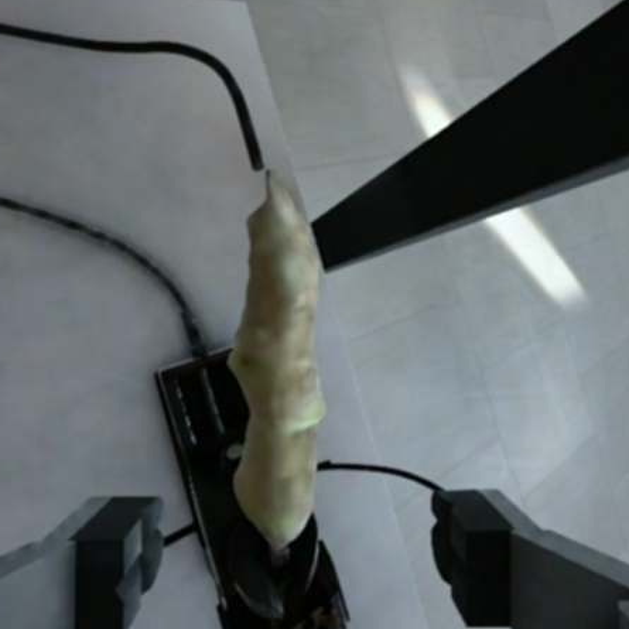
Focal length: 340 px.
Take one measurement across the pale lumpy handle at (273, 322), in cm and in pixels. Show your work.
Real size ≈ 19.5 cm
Edge pixels: (266, 169), (284, 563)
Apparent size = √((284 − 266)² + (563 − 169)²) = 394 px
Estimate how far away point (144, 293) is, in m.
0.253
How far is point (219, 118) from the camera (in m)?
0.288
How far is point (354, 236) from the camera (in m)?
0.295
